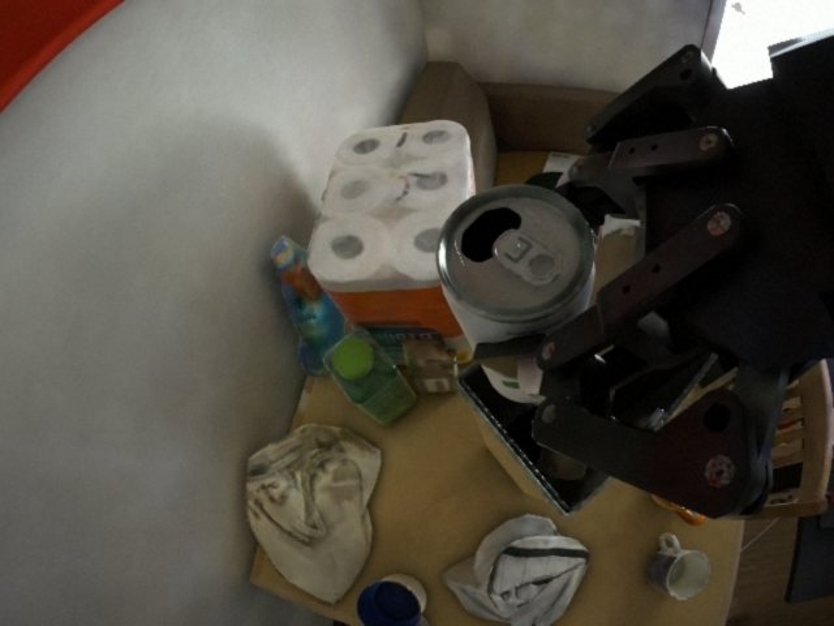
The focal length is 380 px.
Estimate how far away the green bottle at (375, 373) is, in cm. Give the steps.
Physical size ≈ 8.2 cm
Endpoints: (346, 396), (392, 360)
Apparent size = sqrt((392 - 346)^2 + (396 - 360)^2) = 58 px
Distance from the camera = focal length * physical size / apparent size = 380 * 8.2 / 58 = 53.7 cm
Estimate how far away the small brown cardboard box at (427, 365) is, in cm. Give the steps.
Physical size ≈ 7.9 cm
Endpoints: (406, 366), (457, 364)
Apparent size = sqrt((457 - 406)^2 + (366 - 364)^2) = 51 px
Distance from the camera = focal length * physical size / apparent size = 380 * 7.9 / 51 = 58.9 cm
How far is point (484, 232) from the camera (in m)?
0.148
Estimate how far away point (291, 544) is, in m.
0.506
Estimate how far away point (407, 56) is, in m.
1.019
